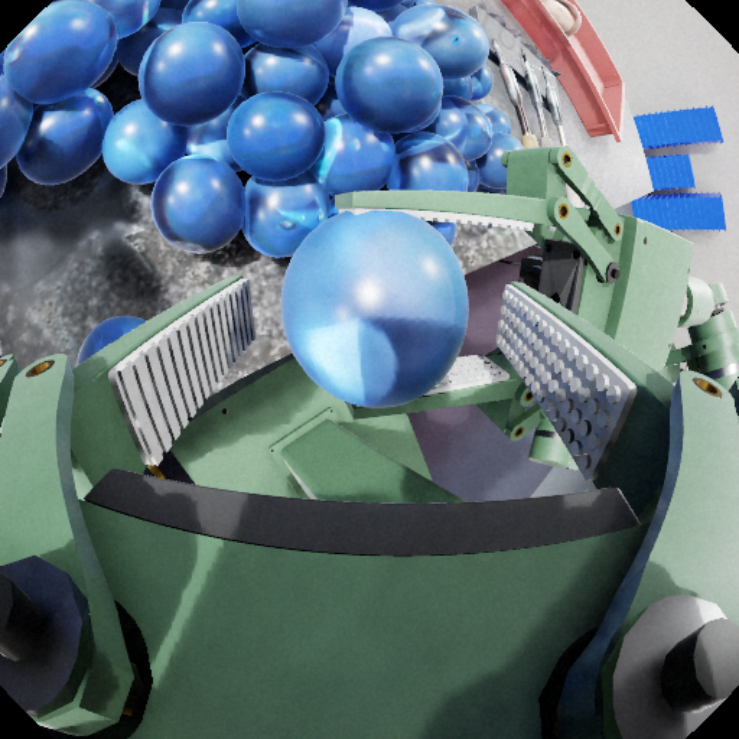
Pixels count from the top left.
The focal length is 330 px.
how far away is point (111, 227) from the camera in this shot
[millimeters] 174
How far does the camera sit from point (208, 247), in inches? 7.3
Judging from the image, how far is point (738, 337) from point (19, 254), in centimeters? 58.6
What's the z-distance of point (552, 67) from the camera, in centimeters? 43.7
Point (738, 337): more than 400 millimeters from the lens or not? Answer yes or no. No
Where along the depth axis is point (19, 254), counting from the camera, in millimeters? 135
